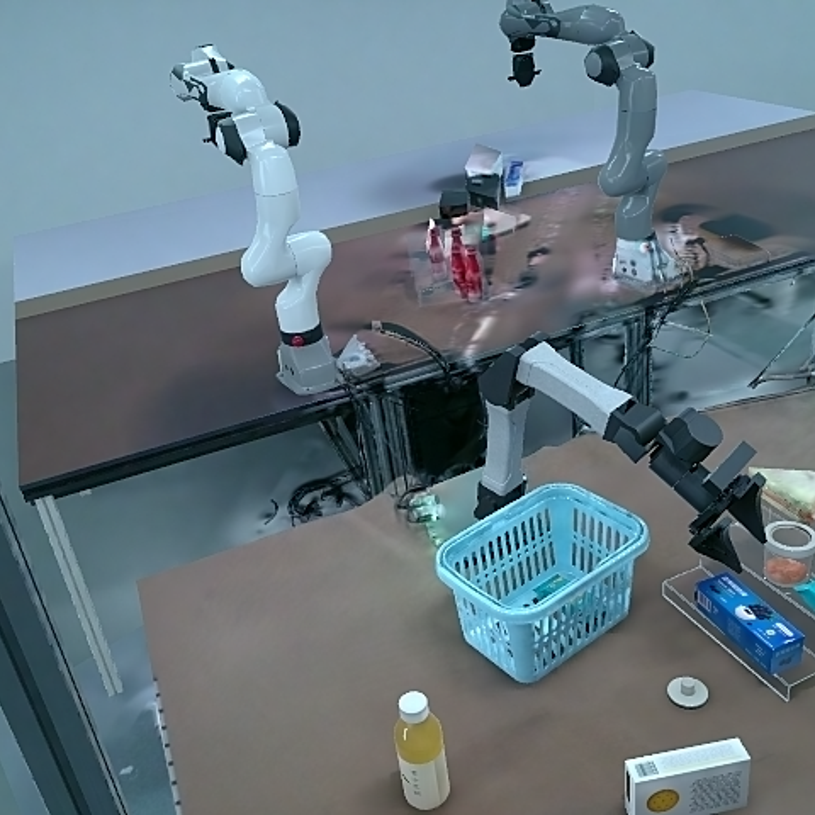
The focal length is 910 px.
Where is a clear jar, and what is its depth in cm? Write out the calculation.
Position in the image: (786, 539)
Opposite edges: (790, 521), (790, 589)
Size in the image = 589 − 521 = 68 px
Physical size ≈ 10.7 cm
Distance = focal length × physical size / size in the image = 910 × 10.7 / 68 = 143.2 cm
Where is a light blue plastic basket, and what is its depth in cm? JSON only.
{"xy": [520, 632], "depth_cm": 140.3}
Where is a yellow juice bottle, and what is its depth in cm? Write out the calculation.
Position in the image: (428, 737)
Opposite edges: (399, 765), (444, 758)
Size in the image = √((444 − 399)² + (765 − 758)²) = 46 px
Physical size ≈ 6.4 cm
Distance = focal length × physical size / size in the image = 910 × 6.4 / 46 = 126.6 cm
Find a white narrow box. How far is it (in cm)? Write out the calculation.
Position in the image: (698, 771)
Opposite edges: (626, 795), (750, 770)
Size in the image = √((750 − 626)² + (795 − 770)²) = 126 px
Physical size ≈ 16.3 cm
Distance = focal length × physical size / size in the image = 910 × 16.3 / 126 = 117.7 cm
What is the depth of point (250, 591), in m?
1.765
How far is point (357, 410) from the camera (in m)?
2.437
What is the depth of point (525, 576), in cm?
164.9
